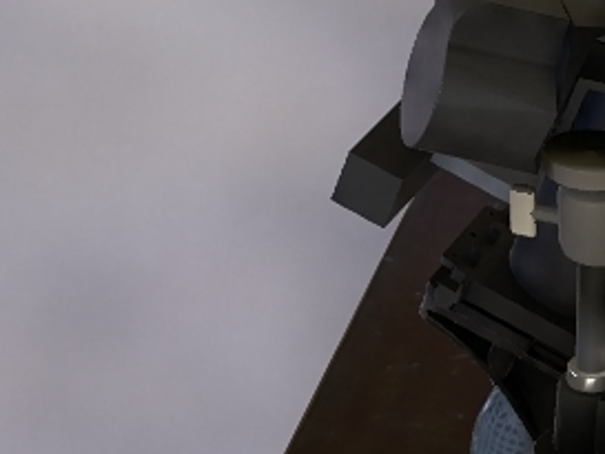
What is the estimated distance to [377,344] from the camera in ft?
5.75

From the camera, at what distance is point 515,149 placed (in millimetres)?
1272

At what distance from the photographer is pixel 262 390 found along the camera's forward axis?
2.37m

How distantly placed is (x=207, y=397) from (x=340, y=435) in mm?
723

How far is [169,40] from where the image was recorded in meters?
2.26

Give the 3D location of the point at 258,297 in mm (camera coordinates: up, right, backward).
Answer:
(-51, -32, -2338)

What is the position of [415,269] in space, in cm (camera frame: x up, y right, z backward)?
(-2.4, 6.3, -182.9)

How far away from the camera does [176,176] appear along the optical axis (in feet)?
7.58

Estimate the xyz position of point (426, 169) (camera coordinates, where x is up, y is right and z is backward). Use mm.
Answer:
(24, 51, -1344)

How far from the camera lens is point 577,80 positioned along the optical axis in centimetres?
126.6

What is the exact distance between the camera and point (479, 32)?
125.8 cm

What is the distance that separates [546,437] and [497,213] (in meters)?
0.24

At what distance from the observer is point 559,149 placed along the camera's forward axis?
109.0cm

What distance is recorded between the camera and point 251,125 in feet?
7.47
